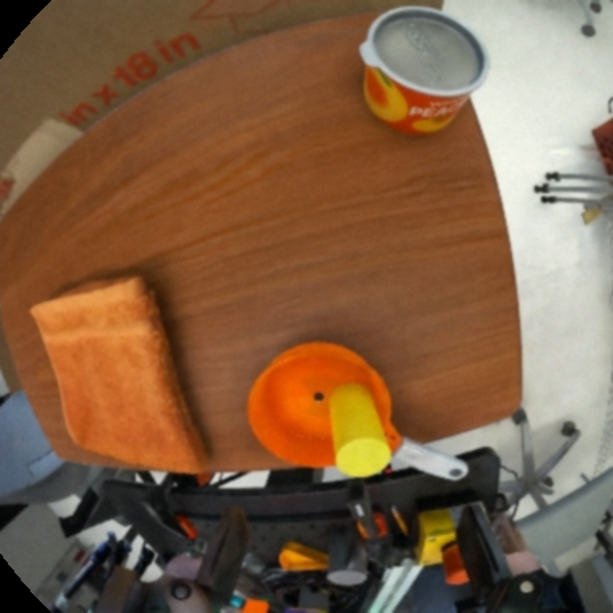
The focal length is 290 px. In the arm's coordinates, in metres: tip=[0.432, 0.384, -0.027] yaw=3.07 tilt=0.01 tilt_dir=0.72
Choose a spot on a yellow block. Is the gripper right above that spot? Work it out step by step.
Yellow block: pixel (348, 415)
Going straight down, the gripper lands at: (352, 456)
Offset right in the image ≈ -0.002 m
Offset up in the image ≈ 0.012 m
Image right, in the arm's axes = (cos(yaw), sin(yaw)) = (cos(3.07), sin(3.07)) = (-0.997, 0.072)
Image up, in the arm's axes = (-sin(yaw), cos(yaw)) = (-0.072, -0.997)
Move = offset right * image right + offset up * image up = -0.002 * (-0.997, 0.072) + 0.012 * (-0.072, -0.997) = (0.001, -0.012) m
Goal = tip + move = (0.432, 0.384) + (0.001, -0.012) = (0.433, 0.372) m
Length of the move = sqrt(0.001^2 + (-0.012)^2) = 0.012 m
Lined up (within 0.02 m)? 0.012 < 0.02, so yes
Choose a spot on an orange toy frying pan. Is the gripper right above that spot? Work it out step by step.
Orange toy frying pan: pixel (281, 415)
Going straight down, the gripper lands at: (352, 456)
Offset right in the image ≈ -0.050 m
Offset up in the image ≈ -0.012 m, after correcting for the viewing angle (in raw pixels, the point is above the landing spot)
Image right, in the arm's axes = (cos(yaw), sin(yaw)) = (cos(3.07), sin(3.07)) = (-0.997, 0.072)
Image up, in the arm's axes = (-sin(yaw), cos(yaw)) = (-0.072, -0.997)
Move = offset right * image right + offset up * image up = -0.050 * (-0.997, 0.072) + (-0.012) * (-0.072, -0.997) = (0.051, 0.008) m
Goal = tip + move = (0.432, 0.384) + (0.051, 0.008) = (0.483, 0.392) m
Length of the move = sqrt(0.051^2 + 0.008^2) = 0.052 m
Lined up (within 0.02 m)? 0.052 >= 0.02, so no
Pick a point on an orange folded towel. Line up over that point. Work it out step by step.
Orange folded towel: pixel (133, 420)
Going straight down, the gripper lands at: (352, 456)
Offset right in the image ≈ -0.185 m
Offset up in the image ≈ -0.027 m, after correcting for the viewing angle (in raw pixels, the point is above the landing spot)
Image right, in the arm's axes = (cos(yaw), sin(yaw)) = (cos(3.07), sin(3.07)) = (-0.997, 0.072)
Image up, in the arm's axes = (-sin(yaw), cos(yaw)) = (-0.072, -0.997)
Move = offset right * image right + offset up * image up = -0.185 * (-0.997, 0.072) + (-0.027) * (-0.072, -0.997) = (0.186, 0.014) m
Goal = tip + move = (0.432, 0.384) + (0.186, 0.014) = (0.618, 0.398) m
Length of the move = sqrt(0.186^2 + 0.014^2) = 0.187 m
Already lined up (within 0.02 m)? 0.187 >= 0.02, so no
